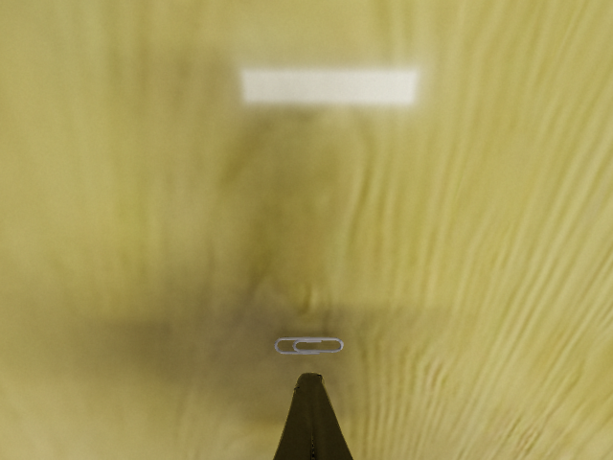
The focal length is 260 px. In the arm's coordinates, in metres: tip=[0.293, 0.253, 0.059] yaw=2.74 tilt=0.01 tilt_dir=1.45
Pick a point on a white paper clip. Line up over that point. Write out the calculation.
White paper clip: at (297, 351)
Where the gripper would land: (308, 344)
Gap right in the picture ≈ -0.005 m
Gap up in the picture ≈ -0.001 m
Picture right, in the arm's axes = (cos(yaw), sin(yaw)) = (cos(2.74), sin(2.74)) = (-0.920, 0.391)
Picture up, in the arm's axes = (-sin(yaw), cos(yaw)) = (-0.391, -0.920)
Move = gap right × picture right + gap up × picture up = -0.005 × (-0.920, 0.391) + (-0.001) × (-0.391, -0.920) = (0.005, -0.001) m
Goal = tip + move = (0.293, 0.253) + (0.005, -0.001) = (0.298, 0.252) m
Length of the move = √(0.005² + (-0.001)²) = 0.005 m
Lined up before moving (within 0.02 m)? 0.005 < 0.02, so yes
